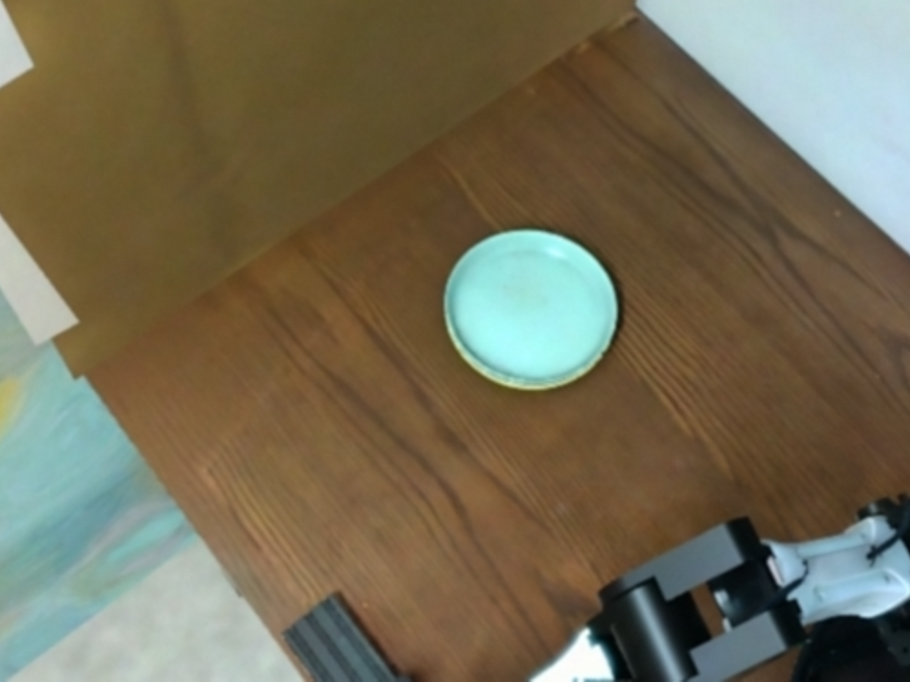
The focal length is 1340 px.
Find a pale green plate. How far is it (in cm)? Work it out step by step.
Pixel: (544, 316)
Opposite edges: (445, 307), (616, 307)
Apparent size = 616 − 445 = 171 px
Real size ≈ 18.5 cm
Depth = focal length × real size ÷ apparent size = 1340 × 18.5 ÷ 171 = 145.0 cm
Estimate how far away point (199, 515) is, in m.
1.339
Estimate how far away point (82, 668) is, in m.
1.954
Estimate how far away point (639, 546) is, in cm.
134.1
